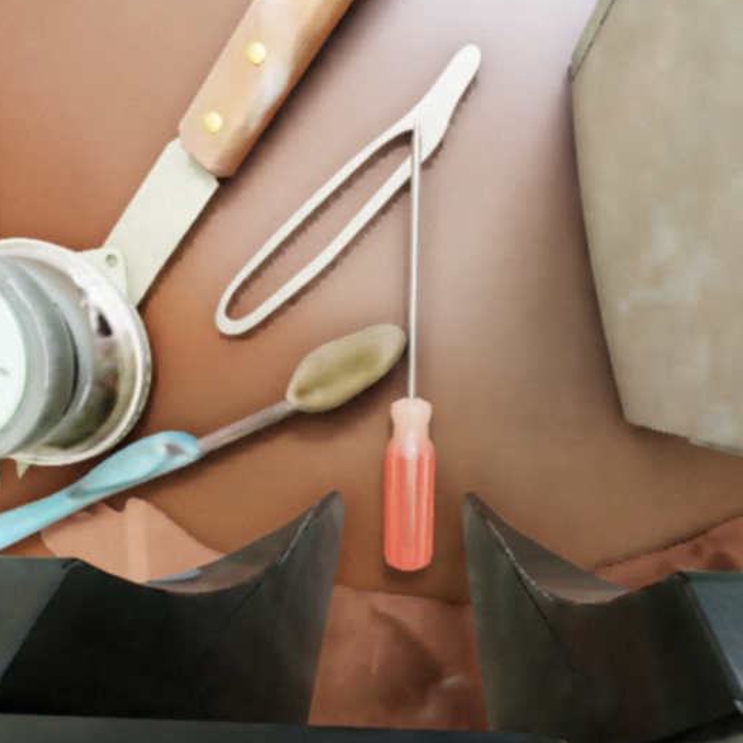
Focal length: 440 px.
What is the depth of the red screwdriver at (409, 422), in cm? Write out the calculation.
Real size ≈ 12.1 cm
Opposite edges: (409, 199), (409, 570)
Size in pixels = 570 - 199 = 371 px
Distance = focal length · real size / size in pixels = 440 · 12.1 / 371 = 14.4 cm
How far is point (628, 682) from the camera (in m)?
0.042
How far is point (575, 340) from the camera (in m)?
0.151
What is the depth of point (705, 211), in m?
0.088
